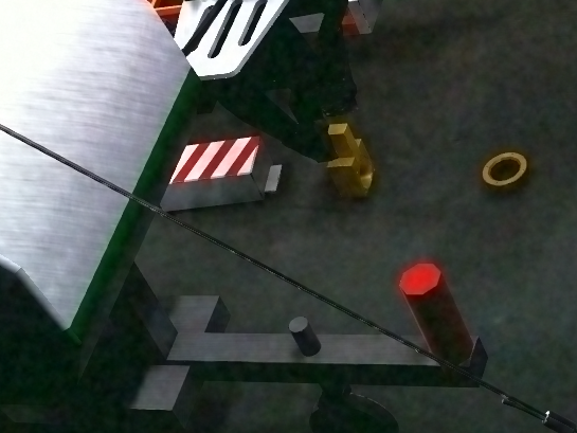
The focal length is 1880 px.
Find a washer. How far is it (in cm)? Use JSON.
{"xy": [518, 159], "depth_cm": 103.0}
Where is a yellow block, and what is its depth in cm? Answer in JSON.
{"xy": [352, 185], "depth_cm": 106.4}
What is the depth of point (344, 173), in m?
1.057
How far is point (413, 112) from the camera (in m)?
1.100
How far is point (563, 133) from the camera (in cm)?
103.7
